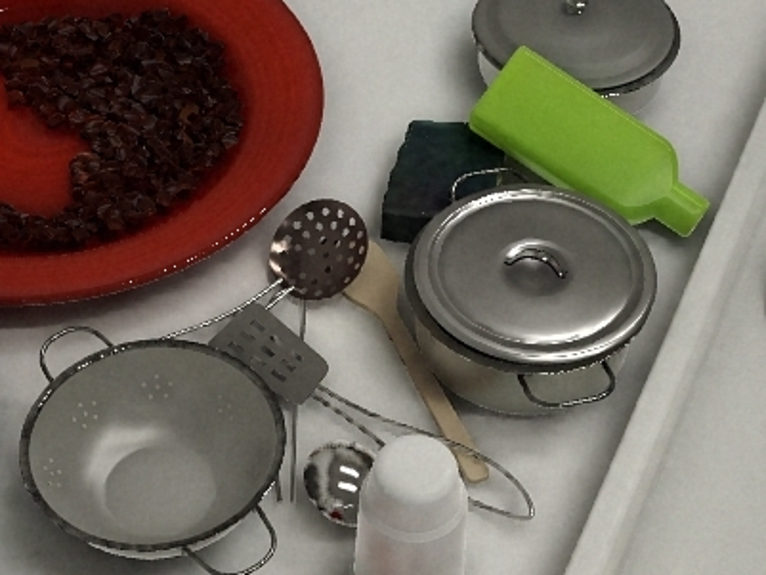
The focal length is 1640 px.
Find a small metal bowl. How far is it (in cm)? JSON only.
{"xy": [117, 449], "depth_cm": 64.2}
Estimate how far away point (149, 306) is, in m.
0.702
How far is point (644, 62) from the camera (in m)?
0.770
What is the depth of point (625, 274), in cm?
66.8
